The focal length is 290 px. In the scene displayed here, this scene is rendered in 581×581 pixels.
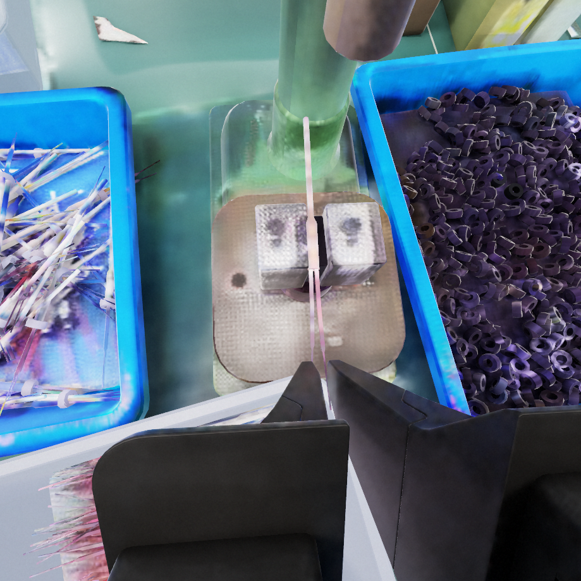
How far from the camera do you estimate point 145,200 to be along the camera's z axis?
219 mm

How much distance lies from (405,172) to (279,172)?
9.6 centimetres

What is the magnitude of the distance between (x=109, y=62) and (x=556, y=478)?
349mm

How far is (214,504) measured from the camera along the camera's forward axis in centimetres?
3.3

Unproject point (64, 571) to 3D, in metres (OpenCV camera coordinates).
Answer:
(-0.118, 0.146, 0.145)

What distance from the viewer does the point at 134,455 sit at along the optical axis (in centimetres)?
3.1

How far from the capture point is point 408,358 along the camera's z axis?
0.669 feet

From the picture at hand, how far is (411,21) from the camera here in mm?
264

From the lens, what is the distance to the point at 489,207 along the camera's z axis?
210 mm

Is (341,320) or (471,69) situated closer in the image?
(341,320)

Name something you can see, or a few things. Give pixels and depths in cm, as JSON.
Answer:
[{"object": "torn white scrap", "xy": [109, 31], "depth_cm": 25.4}]

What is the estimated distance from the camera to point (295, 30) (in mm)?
123

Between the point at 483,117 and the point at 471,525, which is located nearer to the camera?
the point at 471,525

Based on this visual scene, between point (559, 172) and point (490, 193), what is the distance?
6.1 cm

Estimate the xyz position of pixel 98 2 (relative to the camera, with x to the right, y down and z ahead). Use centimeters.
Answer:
(-16.6, -24.9, 26.2)

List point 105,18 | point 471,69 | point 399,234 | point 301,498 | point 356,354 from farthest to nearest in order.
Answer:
point 105,18 > point 471,69 > point 399,234 > point 356,354 > point 301,498

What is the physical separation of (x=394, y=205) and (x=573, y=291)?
0.13 meters

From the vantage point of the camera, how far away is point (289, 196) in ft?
0.59
